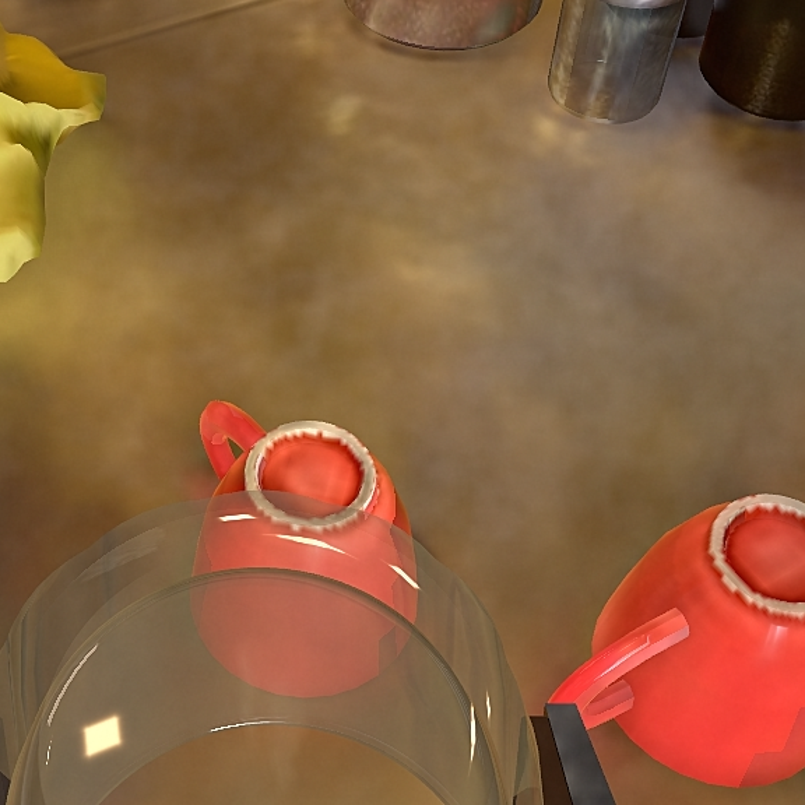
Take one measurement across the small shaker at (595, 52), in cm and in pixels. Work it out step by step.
True size ~ 4.4 cm
Endpoints: (554, 45), (669, 66)
Size in pixels = sqrt((669 - 554)**2 + (66 - 45)**2) = 117 px
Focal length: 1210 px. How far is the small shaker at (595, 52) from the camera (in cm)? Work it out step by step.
Depth = focal length * true size / size in pixels = 1210 * 4.4 / 117 = 45.5 cm
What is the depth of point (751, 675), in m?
0.28
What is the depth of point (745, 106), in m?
0.47
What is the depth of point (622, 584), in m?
0.32
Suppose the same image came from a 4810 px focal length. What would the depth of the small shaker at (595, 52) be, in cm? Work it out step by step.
Depth = focal length * true size / size in pixels = 4810 * 4.4 / 117 = 180.9 cm
